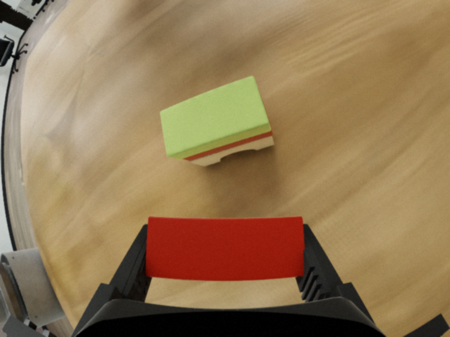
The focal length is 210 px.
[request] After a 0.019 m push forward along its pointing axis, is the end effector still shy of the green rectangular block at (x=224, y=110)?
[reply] Yes.
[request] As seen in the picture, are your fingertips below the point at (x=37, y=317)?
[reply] No.
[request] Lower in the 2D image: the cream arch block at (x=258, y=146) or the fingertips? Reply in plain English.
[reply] In the 2D image, the fingertips appear lower than the cream arch block at (x=258, y=146).
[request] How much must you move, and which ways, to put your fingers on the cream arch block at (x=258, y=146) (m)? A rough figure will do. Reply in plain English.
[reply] 0.02 m right, 0.02 m up and 0.08 m forward to reach the cream arch block at (x=258, y=146).
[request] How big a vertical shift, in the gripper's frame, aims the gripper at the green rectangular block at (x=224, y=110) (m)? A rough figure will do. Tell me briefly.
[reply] A correction of 0.05 m up.
